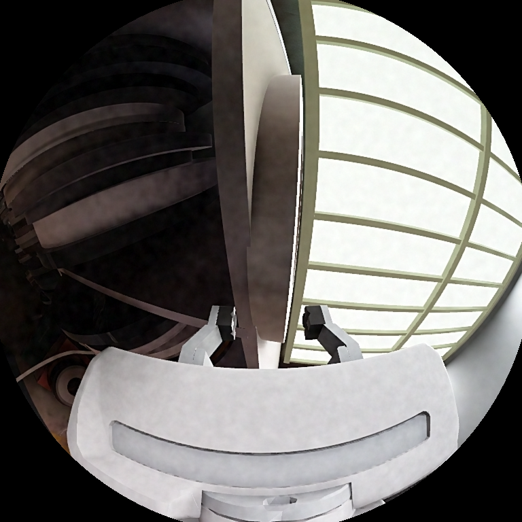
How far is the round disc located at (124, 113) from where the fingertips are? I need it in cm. 23.5 centimetres
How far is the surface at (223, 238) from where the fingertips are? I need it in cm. 21.4 centimetres
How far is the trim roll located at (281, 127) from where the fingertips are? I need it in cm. 11.9 centimetres
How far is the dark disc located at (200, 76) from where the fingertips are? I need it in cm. 28.9 centimetres
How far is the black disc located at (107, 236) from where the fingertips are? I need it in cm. 18.0 centimetres
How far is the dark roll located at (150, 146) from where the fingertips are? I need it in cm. 19.0 centimetres
